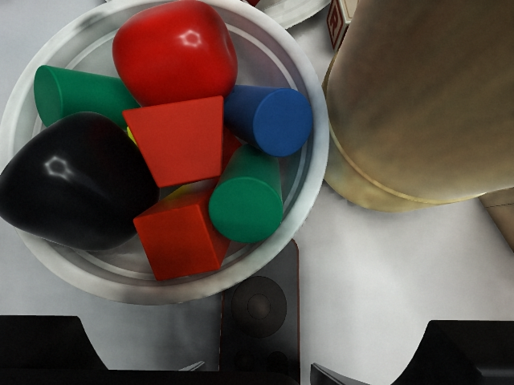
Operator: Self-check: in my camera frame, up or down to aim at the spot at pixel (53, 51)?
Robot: Up.
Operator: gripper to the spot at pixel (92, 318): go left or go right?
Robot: Left.
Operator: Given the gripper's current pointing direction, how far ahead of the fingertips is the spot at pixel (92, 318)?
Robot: 2.4 centimetres.
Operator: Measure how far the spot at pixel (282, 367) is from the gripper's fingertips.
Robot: 1.5 centimetres.
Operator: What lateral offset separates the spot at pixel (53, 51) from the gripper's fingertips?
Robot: 10.1 centimetres left.
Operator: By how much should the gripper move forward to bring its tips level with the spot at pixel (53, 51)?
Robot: 3.3 centimetres.
